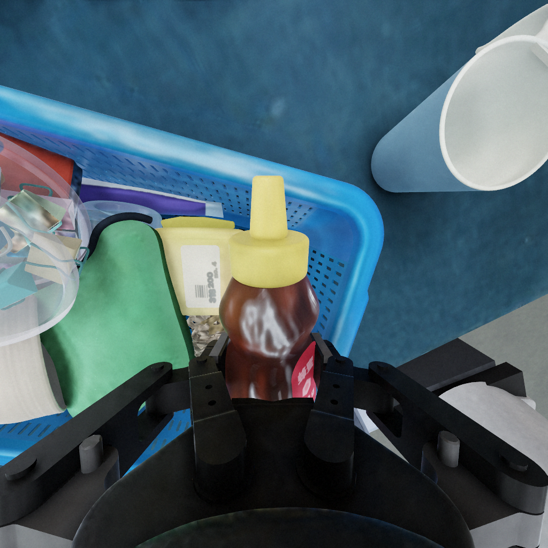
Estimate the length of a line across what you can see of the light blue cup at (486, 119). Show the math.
Real size ≈ 8.1 cm
Edge pixels: (448, 78), (535, 171)
Apparent size = √((535 − 448)² + (171 − 78)²) = 127 px
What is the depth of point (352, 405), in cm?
7.0
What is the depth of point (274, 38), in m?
0.200
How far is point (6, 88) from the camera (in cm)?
11.5
